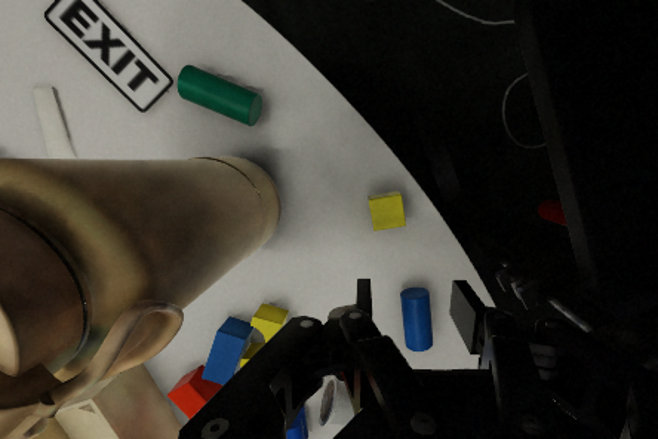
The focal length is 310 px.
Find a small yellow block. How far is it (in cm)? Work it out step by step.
Location: (381, 215)
Edge pixels: (384, 193), (390, 228)
Size in pixels = √((390 − 384)² + (228 − 193)²) = 36 px
Physical size ≈ 3.2 cm
Depth = focal length × physical size / size in pixels = 310 × 3.2 / 36 = 27.6 cm
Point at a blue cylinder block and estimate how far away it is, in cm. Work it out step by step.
Location: (420, 303)
Edge pixels: (414, 287), (420, 351)
Size in pixels = √((420 − 414)² + (351 − 287)²) = 64 px
Physical size ≈ 6.5 cm
Depth = focal length × physical size / size in pixels = 310 × 6.5 / 64 = 31.5 cm
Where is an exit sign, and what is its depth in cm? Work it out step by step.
Location: (102, 30)
Edge pixels: (92, 64), (125, 30)
Size in pixels = √((125 − 92)² + (64 − 30)²) = 47 px
Physical size ≈ 4.2 cm
Depth = focal length × physical size / size in pixels = 310 × 4.2 / 47 = 27.7 cm
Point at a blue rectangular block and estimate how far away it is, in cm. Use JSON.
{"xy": [230, 338], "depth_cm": 30.9}
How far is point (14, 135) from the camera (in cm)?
28.3
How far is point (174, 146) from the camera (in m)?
0.290
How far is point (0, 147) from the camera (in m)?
0.285
